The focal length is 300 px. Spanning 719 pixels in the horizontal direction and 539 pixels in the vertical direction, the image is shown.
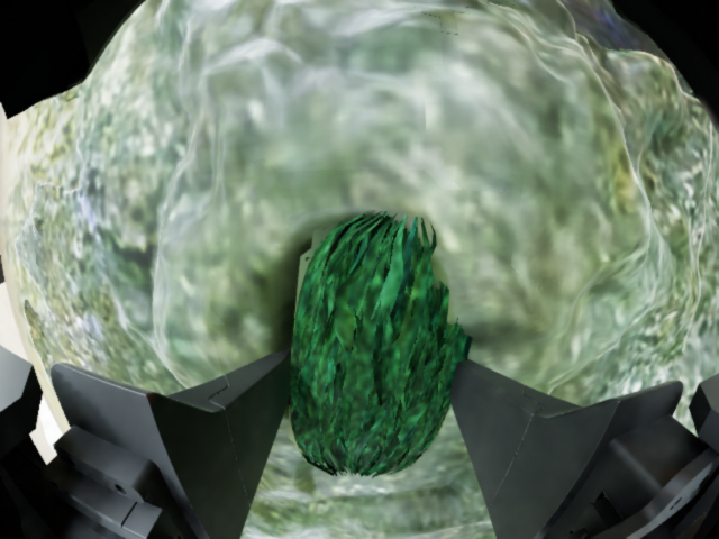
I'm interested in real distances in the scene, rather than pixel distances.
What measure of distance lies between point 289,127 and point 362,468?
12.9 cm

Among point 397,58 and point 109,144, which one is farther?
point 109,144

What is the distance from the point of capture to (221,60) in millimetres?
84

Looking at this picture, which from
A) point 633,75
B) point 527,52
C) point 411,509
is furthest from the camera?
point 411,509

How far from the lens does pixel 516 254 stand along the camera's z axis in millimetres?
77

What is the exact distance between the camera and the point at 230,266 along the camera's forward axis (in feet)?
0.28

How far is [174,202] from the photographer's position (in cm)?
10.9

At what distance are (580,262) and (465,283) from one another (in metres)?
0.04

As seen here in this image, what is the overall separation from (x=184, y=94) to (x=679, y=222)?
27.5cm

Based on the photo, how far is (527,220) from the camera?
7.3 centimetres

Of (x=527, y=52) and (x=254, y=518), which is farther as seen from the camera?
(x=254, y=518)

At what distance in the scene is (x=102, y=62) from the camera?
0.10 metres

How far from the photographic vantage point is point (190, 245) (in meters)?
0.10

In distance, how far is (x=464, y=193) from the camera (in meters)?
0.08

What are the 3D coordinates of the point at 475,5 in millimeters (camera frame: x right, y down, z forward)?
(36, -82, 63)

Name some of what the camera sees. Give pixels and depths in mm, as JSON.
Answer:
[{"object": "dark green seaweed handful", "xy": [376, 365], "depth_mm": 93}]

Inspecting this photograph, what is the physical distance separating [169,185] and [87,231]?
0.228 ft

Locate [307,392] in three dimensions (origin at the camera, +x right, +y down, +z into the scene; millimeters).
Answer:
(-18, 42, 96)
